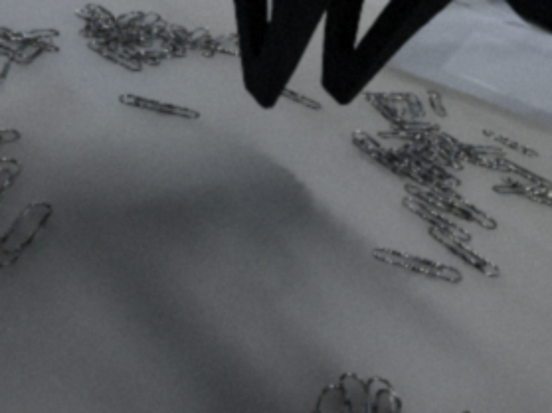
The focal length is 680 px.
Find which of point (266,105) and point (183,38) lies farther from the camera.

point (183,38)

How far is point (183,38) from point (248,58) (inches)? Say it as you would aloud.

five inches

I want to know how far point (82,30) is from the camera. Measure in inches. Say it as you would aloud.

twelve inches

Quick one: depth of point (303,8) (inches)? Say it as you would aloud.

seven inches

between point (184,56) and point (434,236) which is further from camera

point (184,56)

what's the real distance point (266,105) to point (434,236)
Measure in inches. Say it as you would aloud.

three inches

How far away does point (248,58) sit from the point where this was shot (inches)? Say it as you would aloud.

eight inches

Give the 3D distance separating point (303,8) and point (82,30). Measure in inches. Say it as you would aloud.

six inches

